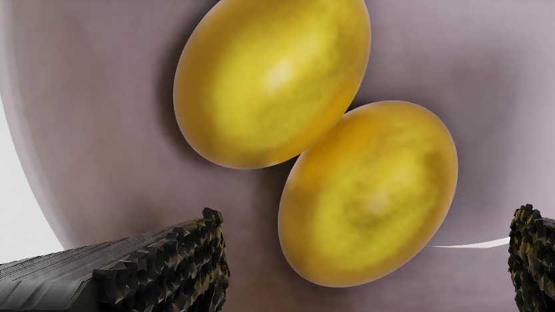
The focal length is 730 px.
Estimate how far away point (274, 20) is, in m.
0.172
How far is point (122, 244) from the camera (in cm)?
11.2
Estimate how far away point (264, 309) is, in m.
0.215
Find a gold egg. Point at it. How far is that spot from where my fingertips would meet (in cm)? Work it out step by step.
Where the fingertips would meet: pixel (369, 242), depth: about 16.1 cm
Gold egg: pixel (355, 202), depth: about 18.9 cm
Ahead = object depth - fingertip depth = 18.9 - 16.1 = 2.8 cm
Right of the fingertips: about -0.3 cm
Down from the fingertips: about -0.8 cm
Straight-line distance = sqrt(ahead^2 + right^2 + down^2) = sqrt(2.8^2 + (-0.3)^2 + (-0.8)^2) = 2.9 cm
